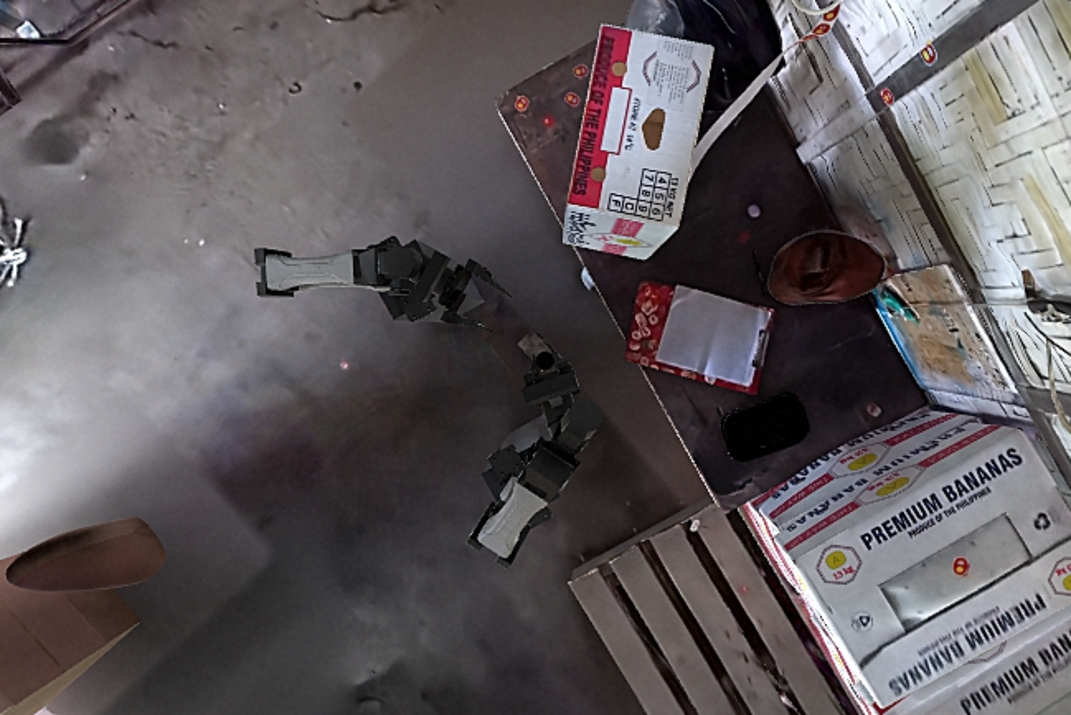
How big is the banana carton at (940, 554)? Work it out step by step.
Real span ≈ 52.9 cm
Edge pixels: (820, 623), (1059, 488)
Span in the image = sqrt((1059 - 820)^2 + (623 - 488)^2) = 274 px
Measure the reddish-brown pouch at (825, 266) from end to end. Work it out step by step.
Real span ≈ 26.5 cm
Edge pixels: (770, 269), (884, 263)
Span in the image = sqrt((884 - 770)^2 + (269 - 263)^2) = 114 px
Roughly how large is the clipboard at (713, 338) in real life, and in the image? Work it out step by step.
Real span ≈ 35.1 cm
Edge pixels: (632, 317), (767, 353)
Span in the image = sqrt((767 - 632)^2 + (353 - 317)^2) = 140 px
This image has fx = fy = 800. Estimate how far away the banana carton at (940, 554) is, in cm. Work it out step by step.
Distance from the camera = focal length * real span / span in the image = 800 * 52.9 / 274 = 154.5 cm
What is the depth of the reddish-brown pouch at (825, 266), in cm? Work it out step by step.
Distance from the camera = focal length * real span / span in the image = 800 * 26.5 / 114 = 186.0 cm
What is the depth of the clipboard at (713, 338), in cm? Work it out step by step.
Distance from the camera = focal length * real span / span in the image = 800 * 35.1 / 140 = 200.6 cm
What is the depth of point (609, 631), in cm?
254.2
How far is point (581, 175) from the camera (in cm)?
148.1
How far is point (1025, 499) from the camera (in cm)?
154.1
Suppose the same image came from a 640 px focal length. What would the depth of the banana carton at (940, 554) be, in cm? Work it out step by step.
Distance from the camera = focal length * real span / span in the image = 640 * 52.9 / 274 = 123.6 cm
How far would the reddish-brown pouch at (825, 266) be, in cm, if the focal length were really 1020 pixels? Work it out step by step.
Distance from the camera = focal length * real span / span in the image = 1020 * 26.5 / 114 = 237.1 cm
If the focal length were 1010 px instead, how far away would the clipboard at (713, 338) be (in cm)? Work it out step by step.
Distance from the camera = focal length * real span / span in the image = 1010 * 35.1 / 140 = 253.2 cm
